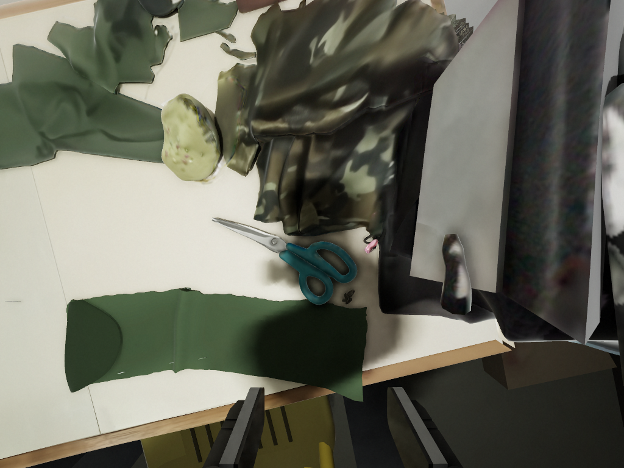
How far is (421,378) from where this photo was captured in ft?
3.434

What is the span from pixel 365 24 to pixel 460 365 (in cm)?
141.8

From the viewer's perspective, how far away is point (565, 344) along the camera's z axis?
3.014 feet

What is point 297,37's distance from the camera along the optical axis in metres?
0.256

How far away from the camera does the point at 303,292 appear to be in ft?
0.891

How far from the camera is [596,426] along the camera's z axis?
1.058 meters

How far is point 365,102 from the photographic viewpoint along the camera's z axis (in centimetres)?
23.6

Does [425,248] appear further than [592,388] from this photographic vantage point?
No

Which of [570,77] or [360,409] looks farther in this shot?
[360,409]

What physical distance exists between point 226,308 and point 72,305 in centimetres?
20.8

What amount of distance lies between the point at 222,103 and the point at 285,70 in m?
0.097

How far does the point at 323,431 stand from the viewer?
0.579m

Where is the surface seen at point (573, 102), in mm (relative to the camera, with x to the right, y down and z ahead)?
(128, -64, 99)

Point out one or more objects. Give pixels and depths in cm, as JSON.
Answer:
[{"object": "yellow green pin cushion", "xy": [185, 159], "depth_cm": 24.9}, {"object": "blue handled scissors", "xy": [290, 255], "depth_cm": 27.0}, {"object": "camouflage cloth", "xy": [335, 103], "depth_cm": 23.5}, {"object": "dark green fabric scrap", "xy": [106, 61], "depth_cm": 26.4}, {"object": "grey flat panel", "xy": [464, 159], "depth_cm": 14.9}]

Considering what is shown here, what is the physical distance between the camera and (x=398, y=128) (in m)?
0.255

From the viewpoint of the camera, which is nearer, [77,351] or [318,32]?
[318,32]

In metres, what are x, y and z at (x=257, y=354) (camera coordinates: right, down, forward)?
(-0.076, 0.167, 0.280)

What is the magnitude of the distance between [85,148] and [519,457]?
6.717 feet
